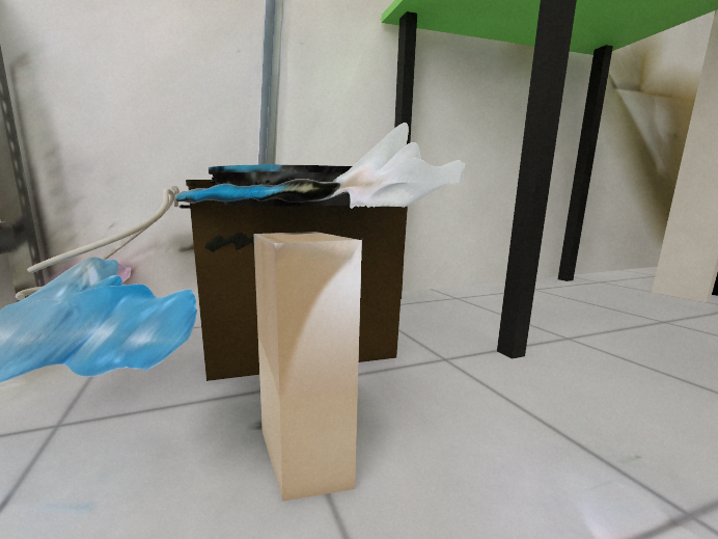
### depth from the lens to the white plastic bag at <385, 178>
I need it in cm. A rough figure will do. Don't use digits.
twenty-nine centimetres

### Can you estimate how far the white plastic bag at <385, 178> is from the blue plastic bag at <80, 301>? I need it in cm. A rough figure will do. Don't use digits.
thirty-four centimetres

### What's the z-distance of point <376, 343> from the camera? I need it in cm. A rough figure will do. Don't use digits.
fifty-six centimetres

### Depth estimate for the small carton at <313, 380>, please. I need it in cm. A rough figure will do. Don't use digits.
twenty-six centimetres

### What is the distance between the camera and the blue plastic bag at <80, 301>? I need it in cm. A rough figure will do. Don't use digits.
twenty-eight centimetres

